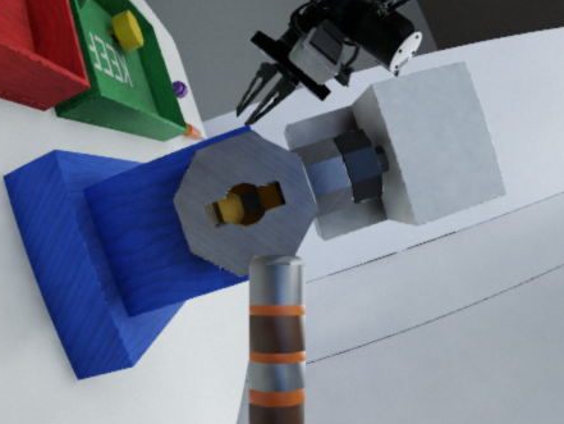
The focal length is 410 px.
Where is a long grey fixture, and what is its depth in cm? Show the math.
Pixel: (216, 215)
Opposite edges: (181, 227), (345, 167)
Size in the image = sqrt((345 - 181)^2 + (227 - 167)^2) = 175 px
Real size ≈ 5.9 cm
Distance = focal length * real size / size in the image = 410 * 5.9 / 175 = 13.8 cm
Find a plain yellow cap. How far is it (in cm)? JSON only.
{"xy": [123, 23], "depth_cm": 34.0}
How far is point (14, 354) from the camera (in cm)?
13.3
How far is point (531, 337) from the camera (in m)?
0.332
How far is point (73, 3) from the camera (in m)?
0.206
